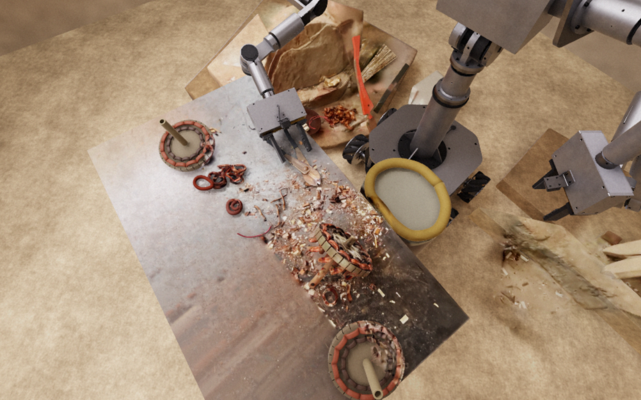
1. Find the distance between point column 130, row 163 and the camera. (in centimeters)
87 centimeters.
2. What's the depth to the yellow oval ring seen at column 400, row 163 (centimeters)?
122 centimeters.
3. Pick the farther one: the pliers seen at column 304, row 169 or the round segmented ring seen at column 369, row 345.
The pliers.
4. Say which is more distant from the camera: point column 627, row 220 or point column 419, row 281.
Point column 627, row 220.
